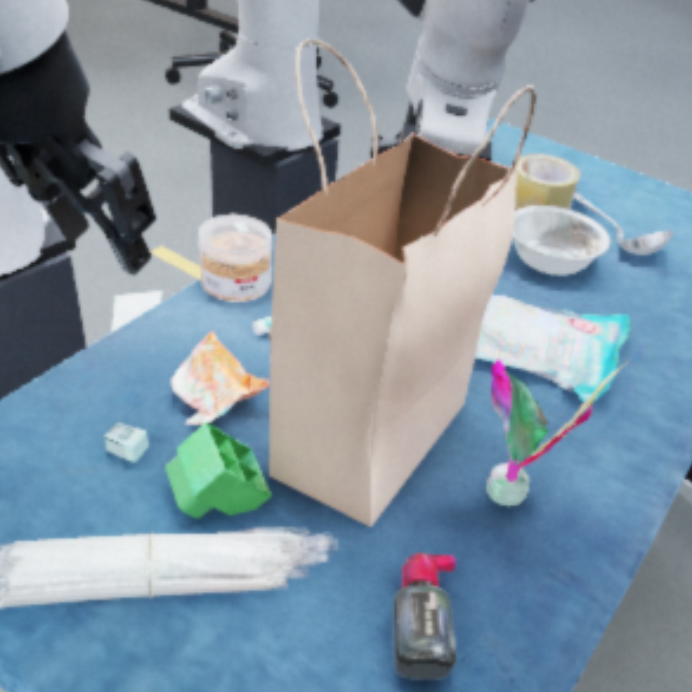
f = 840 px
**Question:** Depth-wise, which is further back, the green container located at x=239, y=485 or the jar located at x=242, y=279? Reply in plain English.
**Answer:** Given the green container located at x=239, y=485 and the jar located at x=242, y=279, the farther one from the lens is the jar.

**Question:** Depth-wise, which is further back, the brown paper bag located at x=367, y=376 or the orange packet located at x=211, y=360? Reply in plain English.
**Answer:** Given the brown paper bag located at x=367, y=376 and the orange packet located at x=211, y=360, the farther one from the lens is the orange packet.

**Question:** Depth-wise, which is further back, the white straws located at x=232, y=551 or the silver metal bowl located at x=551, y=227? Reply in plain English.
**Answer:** Given the white straws located at x=232, y=551 and the silver metal bowl located at x=551, y=227, the farther one from the lens is the silver metal bowl.

